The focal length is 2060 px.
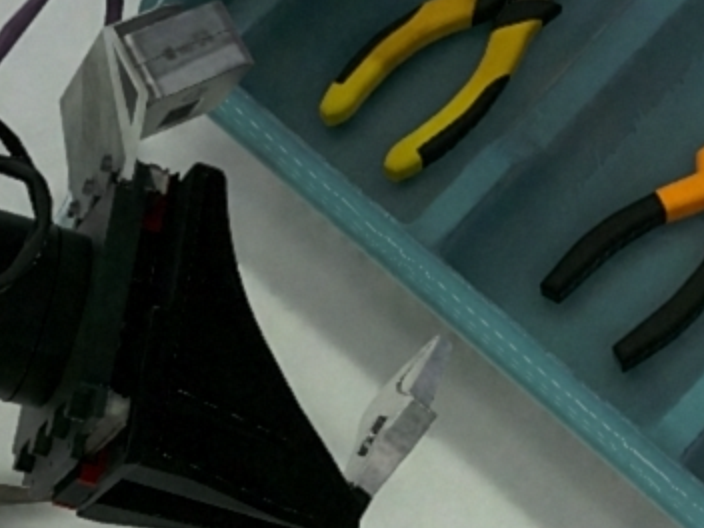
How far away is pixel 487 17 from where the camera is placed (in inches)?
34.18

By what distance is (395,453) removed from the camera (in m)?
0.65

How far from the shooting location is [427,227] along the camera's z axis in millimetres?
787

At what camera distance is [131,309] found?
0.63 m

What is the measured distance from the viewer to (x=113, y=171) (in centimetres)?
63.6

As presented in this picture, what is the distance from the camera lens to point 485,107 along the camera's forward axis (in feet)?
2.78

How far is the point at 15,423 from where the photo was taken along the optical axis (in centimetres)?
83.4

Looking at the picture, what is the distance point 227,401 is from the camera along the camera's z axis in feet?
2.08
